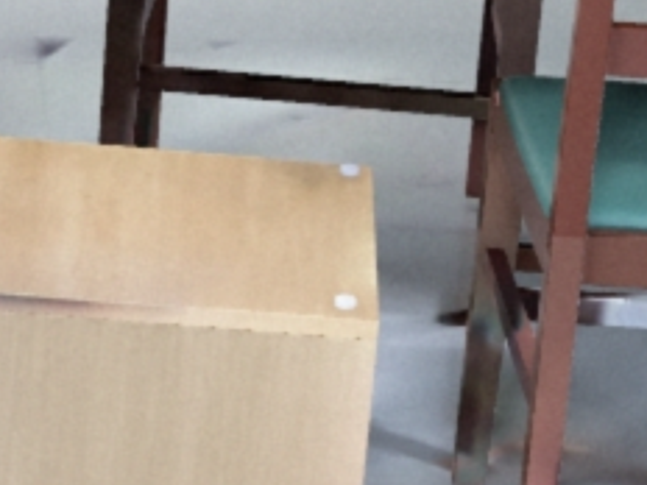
### Need to know the nearer one: the point at column 508, row 140 or the light wooden box near column 62, row 475.
light wooden box near column 62, row 475

### need distance the point at column 269, row 96 to the chair near column 564, row 160
Answer in m.
0.96

### What's the 3D distance the light wooden box near column 62, row 475 to the point at column 288, row 204? Answer in m.
0.35

### From the camera, how far is the chair near column 564, row 160? Answer in m.
3.68

### depth from camera for the point at column 23, row 408
Answer in m.
3.45

### Give me the direct distance from the point at column 319, row 366 to the point at column 508, row 140. Answer in m.
0.61

### Looking at this photo, what's the depth of the point at column 553, row 126? Answer in m.
3.92

